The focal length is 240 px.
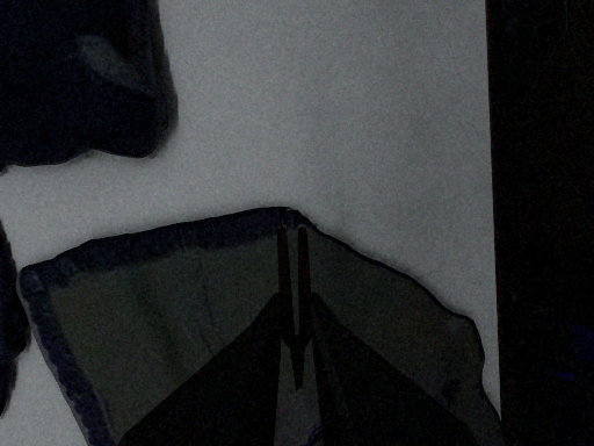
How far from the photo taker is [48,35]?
0.416ft

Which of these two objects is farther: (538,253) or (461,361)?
(538,253)

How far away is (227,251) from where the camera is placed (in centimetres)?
18.4

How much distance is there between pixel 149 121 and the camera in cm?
16.5

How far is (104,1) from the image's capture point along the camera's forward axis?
14.4cm

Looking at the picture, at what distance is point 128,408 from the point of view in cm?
20.4

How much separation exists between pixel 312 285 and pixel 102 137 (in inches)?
7.19

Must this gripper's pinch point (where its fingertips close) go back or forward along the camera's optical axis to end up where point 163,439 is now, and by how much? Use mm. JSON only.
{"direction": "back", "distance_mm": 76}

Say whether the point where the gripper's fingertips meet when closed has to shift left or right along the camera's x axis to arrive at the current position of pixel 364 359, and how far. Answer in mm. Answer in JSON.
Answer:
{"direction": "right", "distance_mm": 17}

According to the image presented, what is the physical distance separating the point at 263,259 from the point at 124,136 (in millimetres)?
130

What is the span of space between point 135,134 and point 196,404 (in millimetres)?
179

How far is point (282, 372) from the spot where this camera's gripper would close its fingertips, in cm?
11.2

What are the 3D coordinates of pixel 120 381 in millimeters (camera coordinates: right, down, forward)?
(-149, 133, 199)

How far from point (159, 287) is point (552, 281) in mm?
538

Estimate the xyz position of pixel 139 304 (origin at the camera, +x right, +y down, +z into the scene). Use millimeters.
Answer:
(-122, 63, 184)

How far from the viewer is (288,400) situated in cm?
19.4

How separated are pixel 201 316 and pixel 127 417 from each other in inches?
4.79

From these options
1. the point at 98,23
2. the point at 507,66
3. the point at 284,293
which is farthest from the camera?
the point at 507,66

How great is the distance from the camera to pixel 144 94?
15.8 centimetres

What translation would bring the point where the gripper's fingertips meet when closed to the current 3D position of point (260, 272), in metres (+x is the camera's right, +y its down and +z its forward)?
(-0.028, 0.000, 0.071)

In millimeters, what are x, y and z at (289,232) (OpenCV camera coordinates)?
(-6, 8, 187)

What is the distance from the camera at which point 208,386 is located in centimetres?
5.0

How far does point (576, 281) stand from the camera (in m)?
0.35

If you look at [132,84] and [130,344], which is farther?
[130,344]

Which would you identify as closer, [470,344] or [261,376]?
[261,376]

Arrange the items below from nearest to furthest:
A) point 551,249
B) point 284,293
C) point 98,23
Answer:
point 284,293, point 98,23, point 551,249

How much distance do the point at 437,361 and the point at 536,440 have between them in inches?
30.10
